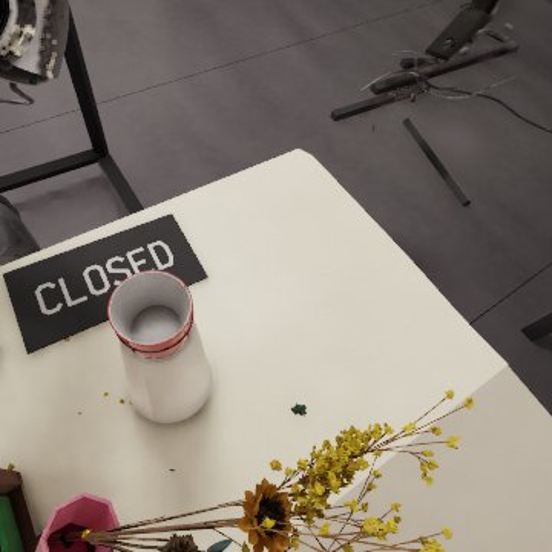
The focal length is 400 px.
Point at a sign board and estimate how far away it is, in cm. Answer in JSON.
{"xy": [57, 287], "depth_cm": 44.2}
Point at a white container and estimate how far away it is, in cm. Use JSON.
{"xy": [141, 319], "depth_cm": 29.0}
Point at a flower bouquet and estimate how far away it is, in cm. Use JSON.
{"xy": [261, 511], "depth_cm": 20.4}
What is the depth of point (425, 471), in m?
0.21
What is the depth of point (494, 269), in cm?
148.9
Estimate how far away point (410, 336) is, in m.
0.46
